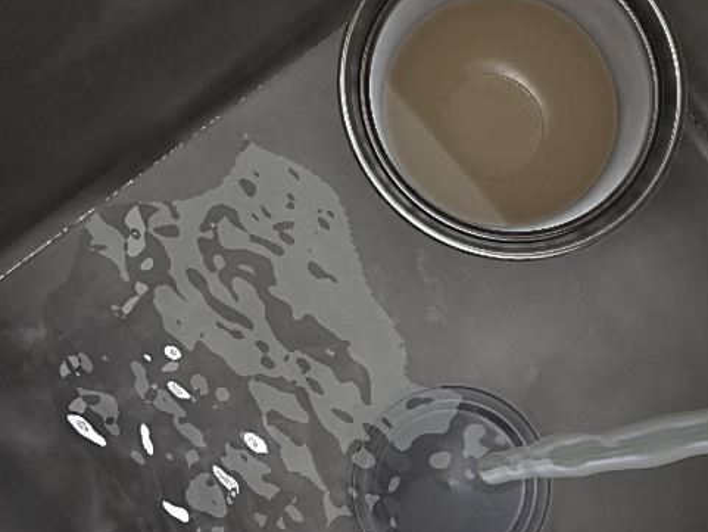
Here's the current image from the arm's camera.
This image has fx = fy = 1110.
Along the camera's viewing axis, the point at (361, 92) is 530 mm out.
The camera sees the point at (0, 74) at a depth of 435 mm.
The distance of the point at (295, 56) from the point at (361, 92) is about 94 mm.
The camera is separated from the point at (193, 190) by 603 mm.
The distance separating the point at (352, 115) and the point at (345, 15) is roughly 114 mm.
The distance from the camera to the point at (345, 15) is 615 mm.
Of the point at (352, 115) and the point at (462, 258), the more distant from the viewpoint is the point at (462, 258).
